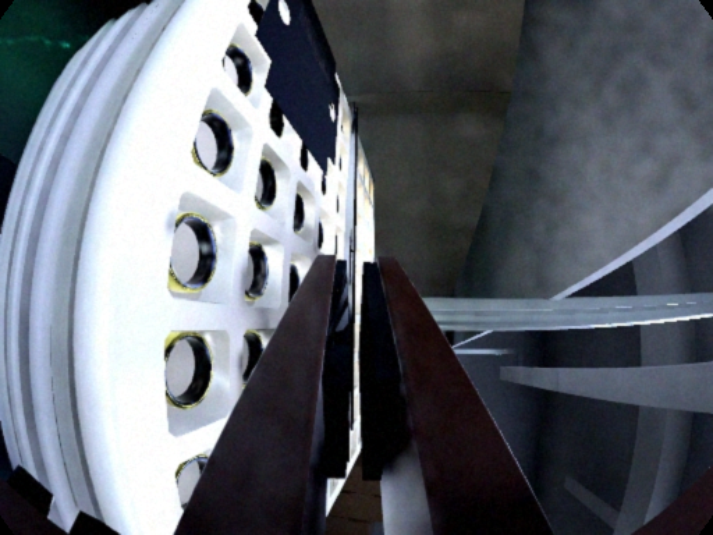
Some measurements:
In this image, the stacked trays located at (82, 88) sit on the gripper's left.
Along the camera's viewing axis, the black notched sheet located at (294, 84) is 12.6 centimetres out.
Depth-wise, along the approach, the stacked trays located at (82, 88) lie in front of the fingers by 5.7 centimetres.
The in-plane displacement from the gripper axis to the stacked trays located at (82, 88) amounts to 14.0 centimetres left and 8.8 centimetres up.
